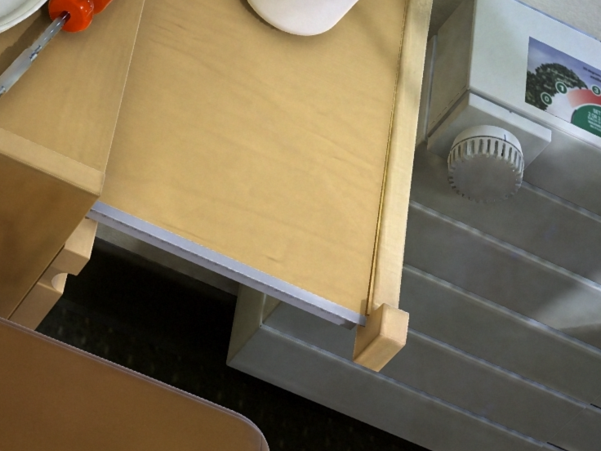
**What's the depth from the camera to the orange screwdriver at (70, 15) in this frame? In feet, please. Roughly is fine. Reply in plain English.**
Looks like 5 ft.

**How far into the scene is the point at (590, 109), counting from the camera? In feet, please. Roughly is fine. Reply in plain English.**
Close to 6 ft.

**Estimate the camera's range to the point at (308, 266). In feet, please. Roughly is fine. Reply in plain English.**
Somewhere near 5 ft.

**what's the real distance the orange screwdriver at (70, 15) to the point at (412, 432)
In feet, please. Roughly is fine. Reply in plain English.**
Roughly 3 ft in a straight line.

